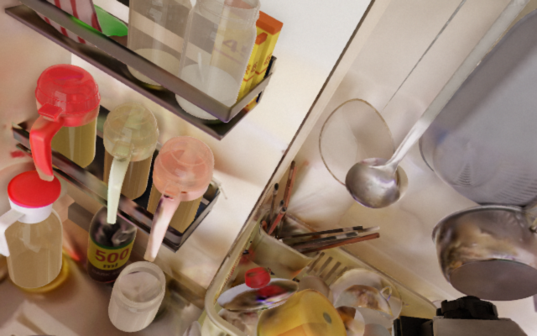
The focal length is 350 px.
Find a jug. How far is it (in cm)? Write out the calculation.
Position in the image: (68, 126)
Edge pixels: (36, 120), (96, 126)
Apparent span = √((96 − 36)² + (126 − 120)²) = 60 px
Actual span ≈ 8.3 cm
Depth = focal length × actual span / apparent span = 350 × 8.3 / 60 = 48.4 cm
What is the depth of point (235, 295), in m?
0.66
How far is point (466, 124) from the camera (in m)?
0.49
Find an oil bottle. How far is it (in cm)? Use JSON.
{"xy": [28, 243], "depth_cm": 54.1}
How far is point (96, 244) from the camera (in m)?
0.60
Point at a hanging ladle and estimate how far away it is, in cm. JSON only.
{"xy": [392, 183], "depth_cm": 52.3}
